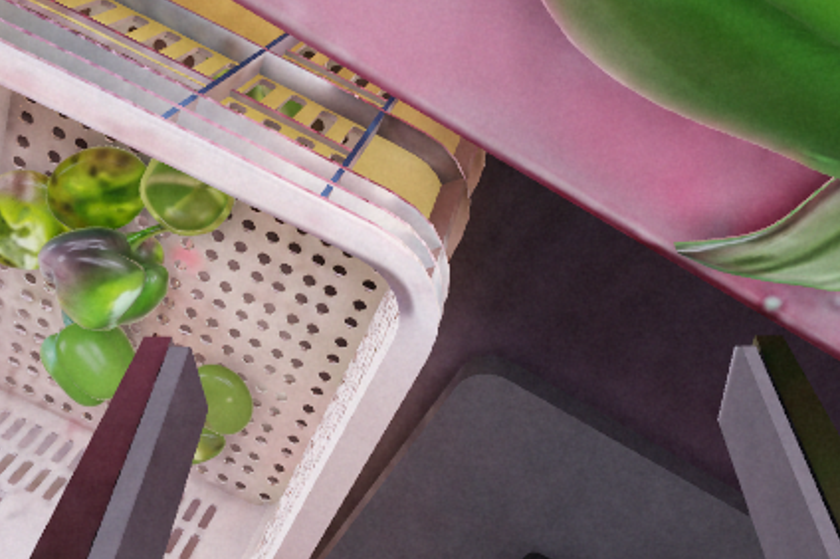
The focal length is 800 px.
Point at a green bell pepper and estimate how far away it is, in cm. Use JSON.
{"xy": [72, 266], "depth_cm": 58.2}
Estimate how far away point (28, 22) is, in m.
0.31
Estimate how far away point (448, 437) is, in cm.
65.6
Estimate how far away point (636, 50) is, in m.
0.12
